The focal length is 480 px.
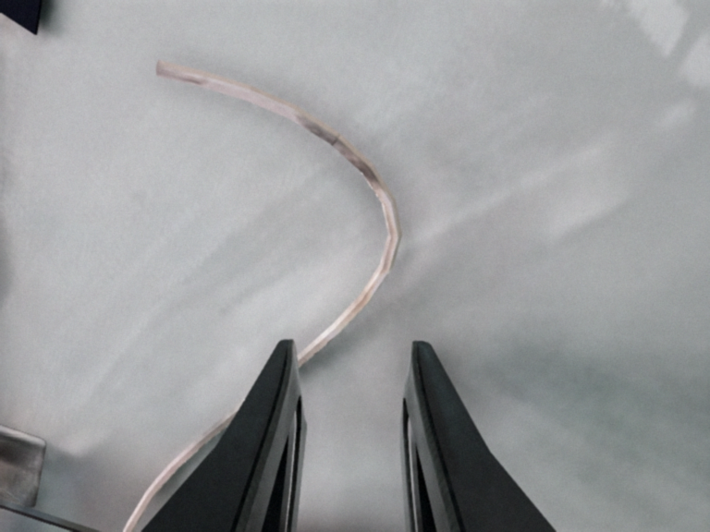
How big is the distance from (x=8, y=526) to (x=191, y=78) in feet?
0.58

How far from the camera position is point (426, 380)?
0.311ft

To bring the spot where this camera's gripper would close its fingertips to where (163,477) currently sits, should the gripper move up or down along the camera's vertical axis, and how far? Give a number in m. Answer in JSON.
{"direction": "down", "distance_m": 0.045}

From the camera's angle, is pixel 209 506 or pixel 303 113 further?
pixel 303 113

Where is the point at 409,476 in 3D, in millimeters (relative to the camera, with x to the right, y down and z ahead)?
(11, 43, 100)

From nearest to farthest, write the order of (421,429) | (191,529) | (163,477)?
(191,529)
(421,429)
(163,477)

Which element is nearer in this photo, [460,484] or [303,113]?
[460,484]

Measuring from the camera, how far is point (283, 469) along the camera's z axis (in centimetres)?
10.1

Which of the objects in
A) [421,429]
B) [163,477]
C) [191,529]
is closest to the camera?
[191,529]

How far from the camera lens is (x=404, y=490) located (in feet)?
0.34

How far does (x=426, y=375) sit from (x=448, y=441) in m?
0.02

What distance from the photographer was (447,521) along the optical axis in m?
0.07

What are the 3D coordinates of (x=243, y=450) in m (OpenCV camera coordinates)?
(-0.018, 0.029, 0.077)

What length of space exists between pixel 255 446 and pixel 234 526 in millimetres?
15

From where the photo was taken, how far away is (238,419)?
0.274 feet

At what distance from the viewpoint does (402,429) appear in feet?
0.34

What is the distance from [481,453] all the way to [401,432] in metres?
0.03

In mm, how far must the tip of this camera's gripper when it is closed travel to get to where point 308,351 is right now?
21

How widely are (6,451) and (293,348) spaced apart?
119mm

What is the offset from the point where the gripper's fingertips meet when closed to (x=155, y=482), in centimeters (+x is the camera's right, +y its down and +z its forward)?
(-6.2, 4.7, 4.3)

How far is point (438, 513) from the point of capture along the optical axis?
0.07 meters

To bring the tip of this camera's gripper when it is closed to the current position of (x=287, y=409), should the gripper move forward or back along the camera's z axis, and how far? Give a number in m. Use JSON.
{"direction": "back", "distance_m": 0.018}

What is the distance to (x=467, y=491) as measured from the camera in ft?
0.23

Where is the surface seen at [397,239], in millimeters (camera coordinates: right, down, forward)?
(9, -6, 108)

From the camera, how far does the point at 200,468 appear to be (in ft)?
0.24

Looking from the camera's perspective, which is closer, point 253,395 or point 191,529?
point 191,529
